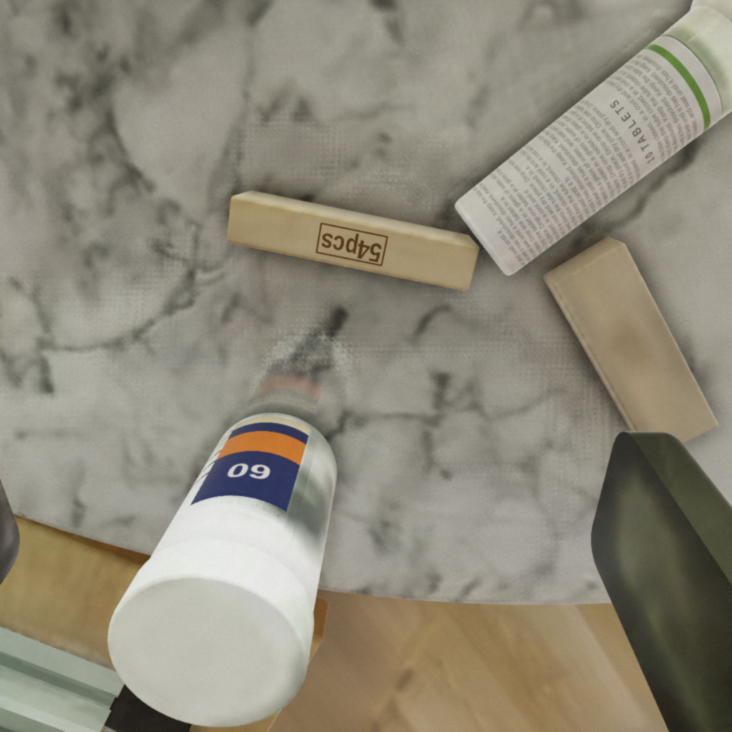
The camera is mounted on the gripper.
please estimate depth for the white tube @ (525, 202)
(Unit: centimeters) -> around 16.5 centimeters
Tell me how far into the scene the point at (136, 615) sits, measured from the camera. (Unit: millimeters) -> around 140 millimeters
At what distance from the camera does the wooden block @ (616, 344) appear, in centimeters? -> around 19.2 centimeters
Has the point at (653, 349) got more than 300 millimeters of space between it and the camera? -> no
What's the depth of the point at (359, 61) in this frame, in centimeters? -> around 18.0 centimeters
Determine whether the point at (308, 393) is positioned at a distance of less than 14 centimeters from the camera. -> no
